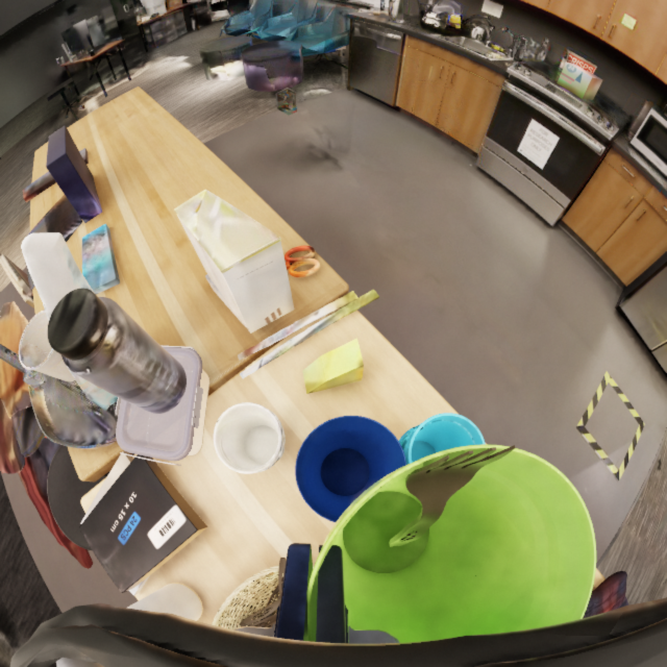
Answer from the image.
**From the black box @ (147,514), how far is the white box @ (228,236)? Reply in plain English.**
Looks like 382 mm.

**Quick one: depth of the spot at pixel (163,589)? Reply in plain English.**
Approximately 314 mm.

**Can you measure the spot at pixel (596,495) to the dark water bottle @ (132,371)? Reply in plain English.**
They're about 2030 mm apart.

